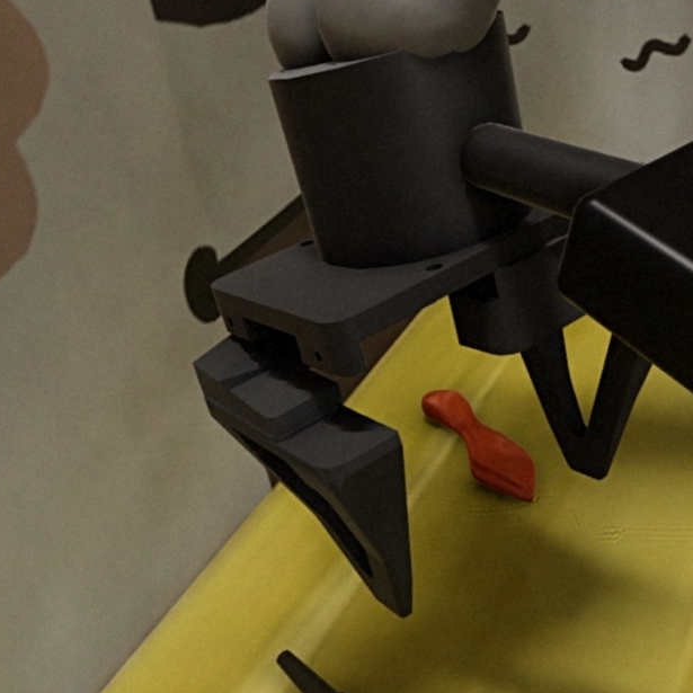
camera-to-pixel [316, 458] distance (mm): 188
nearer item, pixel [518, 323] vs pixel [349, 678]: pixel [518, 323]
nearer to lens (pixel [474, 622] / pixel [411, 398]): pixel [474, 622]
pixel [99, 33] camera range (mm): 277
